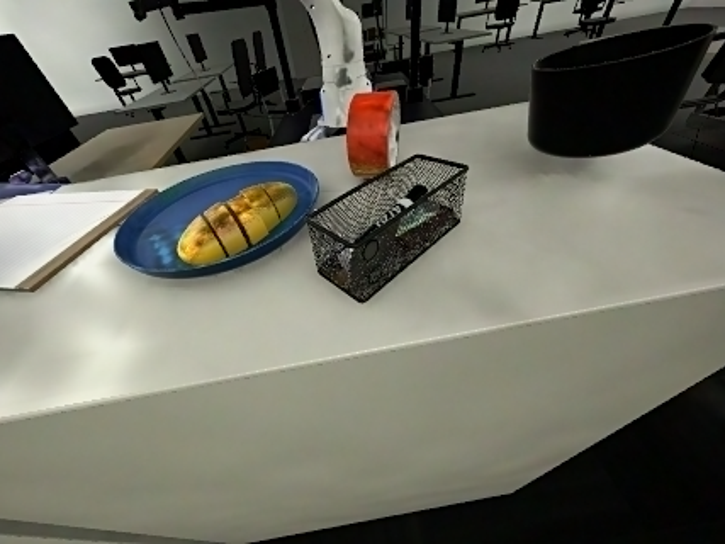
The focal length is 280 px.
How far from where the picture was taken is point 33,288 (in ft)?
0.893

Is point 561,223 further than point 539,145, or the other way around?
point 539,145

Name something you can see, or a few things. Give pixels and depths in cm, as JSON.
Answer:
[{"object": "yellow bread-like food", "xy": [257, 211], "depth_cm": 29.2}, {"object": "black mug", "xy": [610, 84], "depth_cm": 25.0}, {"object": "red tape roll", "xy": [376, 138], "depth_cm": 31.9}, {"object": "black wire mesh holder", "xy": [445, 230], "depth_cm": 28.9}]

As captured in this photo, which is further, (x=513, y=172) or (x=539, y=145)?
(x=513, y=172)

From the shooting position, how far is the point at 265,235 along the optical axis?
30.0 centimetres

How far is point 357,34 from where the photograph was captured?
670 millimetres

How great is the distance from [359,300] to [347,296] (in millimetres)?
14

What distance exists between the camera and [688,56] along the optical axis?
23.6 centimetres

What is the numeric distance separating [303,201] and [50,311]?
0.925ft

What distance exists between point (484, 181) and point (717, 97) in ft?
0.625

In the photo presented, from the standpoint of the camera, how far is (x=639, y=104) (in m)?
0.255

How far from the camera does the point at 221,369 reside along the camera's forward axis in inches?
7.69

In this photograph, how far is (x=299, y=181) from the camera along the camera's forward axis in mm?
395

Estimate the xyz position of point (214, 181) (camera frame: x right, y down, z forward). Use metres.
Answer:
(-0.234, -0.142, 0.420)

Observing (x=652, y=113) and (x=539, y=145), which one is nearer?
(x=652, y=113)

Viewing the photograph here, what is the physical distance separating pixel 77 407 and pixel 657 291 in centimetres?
42.7

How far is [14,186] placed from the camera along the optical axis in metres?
0.561

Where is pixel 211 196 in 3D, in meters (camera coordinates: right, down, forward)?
(-0.223, -0.110, 0.390)
